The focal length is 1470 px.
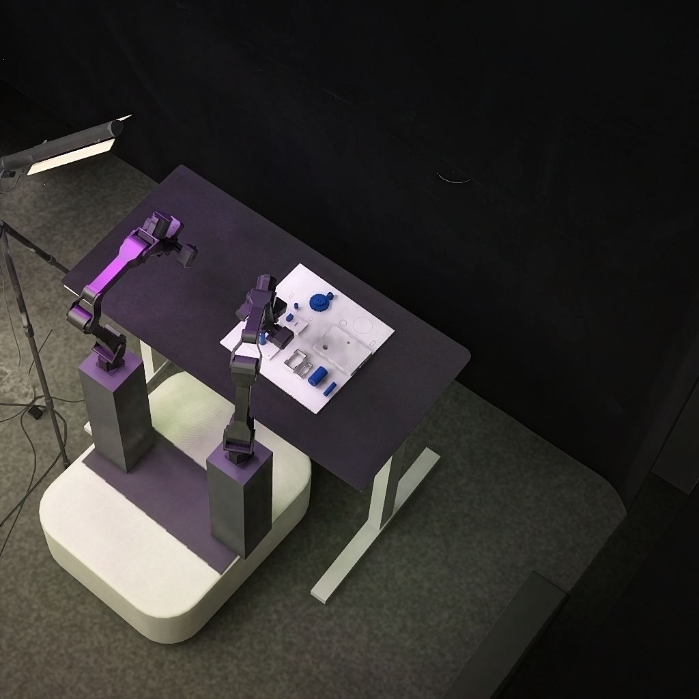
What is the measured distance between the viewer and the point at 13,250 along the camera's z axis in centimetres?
567.8

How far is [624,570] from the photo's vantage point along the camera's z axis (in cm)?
514.0

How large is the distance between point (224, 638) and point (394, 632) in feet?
1.879

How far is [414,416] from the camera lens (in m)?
4.429

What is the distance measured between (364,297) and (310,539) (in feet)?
3.228

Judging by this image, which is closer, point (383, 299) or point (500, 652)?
point (383, 299)

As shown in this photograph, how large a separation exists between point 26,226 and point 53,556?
142.1cm

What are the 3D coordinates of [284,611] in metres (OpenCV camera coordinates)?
(-0.221, 0.888, 5.000)

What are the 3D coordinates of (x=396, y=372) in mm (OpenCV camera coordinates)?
(143, 70, 4501)

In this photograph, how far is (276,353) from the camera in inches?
177.08

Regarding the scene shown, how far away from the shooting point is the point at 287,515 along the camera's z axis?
4.938m

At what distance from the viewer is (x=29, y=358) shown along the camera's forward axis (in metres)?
5.443

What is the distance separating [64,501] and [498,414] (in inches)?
63.62

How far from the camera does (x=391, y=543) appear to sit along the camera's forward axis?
5146mm

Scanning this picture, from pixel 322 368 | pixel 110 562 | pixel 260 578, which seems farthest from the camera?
pixel 260 578

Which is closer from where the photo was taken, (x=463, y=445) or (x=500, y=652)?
(x=500, y=652)

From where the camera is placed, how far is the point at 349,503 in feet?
17.106
